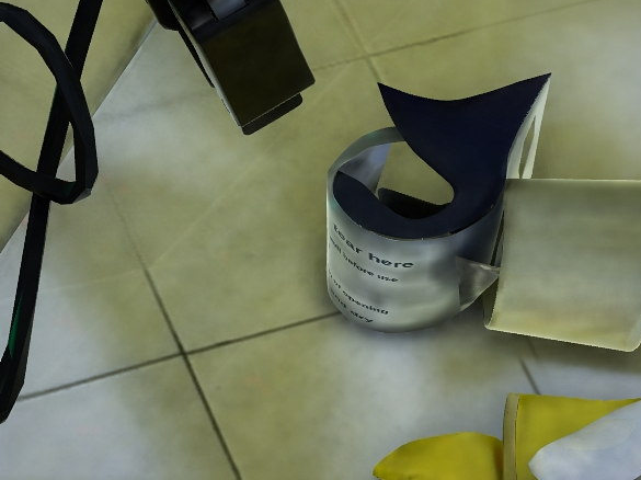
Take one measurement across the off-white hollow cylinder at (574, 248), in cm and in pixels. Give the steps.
Physical size ≈ 5.5 cm
Edges: (560, 340), (586, 179)
Size in pixels = √((586 − 560)² + (340 − 179)²) = 163 px
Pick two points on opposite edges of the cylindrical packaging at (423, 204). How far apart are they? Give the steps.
Physical size ≈ 8.1 cm
Edges: (398, 332), (444, 99)
Size in pixels = √((444 − 398)² + (332 − 99)²) = 237 px
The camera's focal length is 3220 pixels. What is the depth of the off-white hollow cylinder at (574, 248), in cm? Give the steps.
Distance from the camera = focal length × physical size / size in pixels = 3220 × 5.5 / 163 = 108.7 cm
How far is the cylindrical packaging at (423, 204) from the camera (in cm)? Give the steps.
Distance from the camera = focal length × physical size / size in pixels = 3220 × 8.1 / 237 = 110.1 cm
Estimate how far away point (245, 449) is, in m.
1.07
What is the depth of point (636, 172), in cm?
116.2
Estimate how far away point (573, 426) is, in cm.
104.8
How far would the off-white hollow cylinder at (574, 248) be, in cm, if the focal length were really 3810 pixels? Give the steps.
Distance from the camera = focal length × physical size / size in pixels = 3810 × 5.5 / 163 = 128.6 cm
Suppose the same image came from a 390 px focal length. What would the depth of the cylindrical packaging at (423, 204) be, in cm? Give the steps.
Distance from the camera = focal length × physical size / size in pixels = 390 × 8.1 / 237 = 13.3 cm
